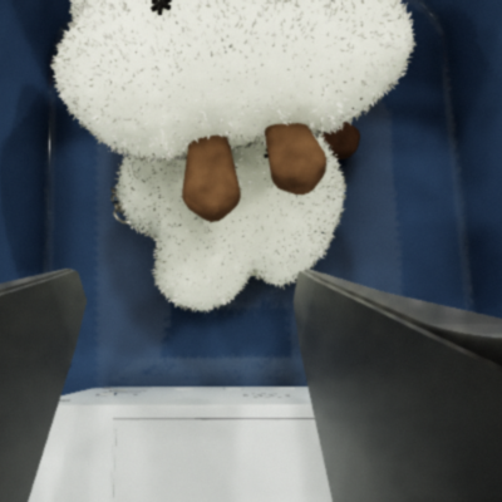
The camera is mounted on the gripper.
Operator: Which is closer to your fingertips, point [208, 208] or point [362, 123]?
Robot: point [208, 208]
